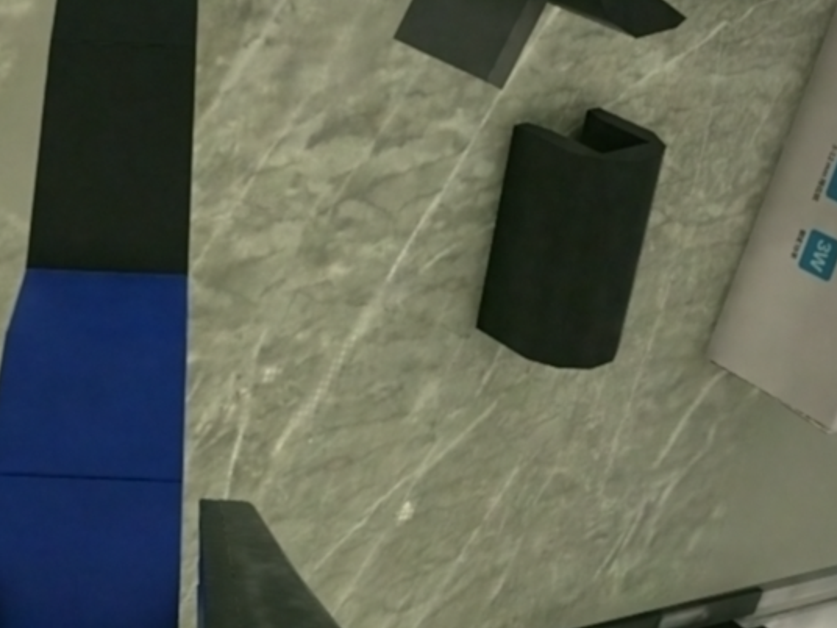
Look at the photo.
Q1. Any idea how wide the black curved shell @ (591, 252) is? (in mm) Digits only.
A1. 48

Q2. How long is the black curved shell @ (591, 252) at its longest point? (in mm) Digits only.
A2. 88

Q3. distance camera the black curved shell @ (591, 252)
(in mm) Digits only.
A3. 521

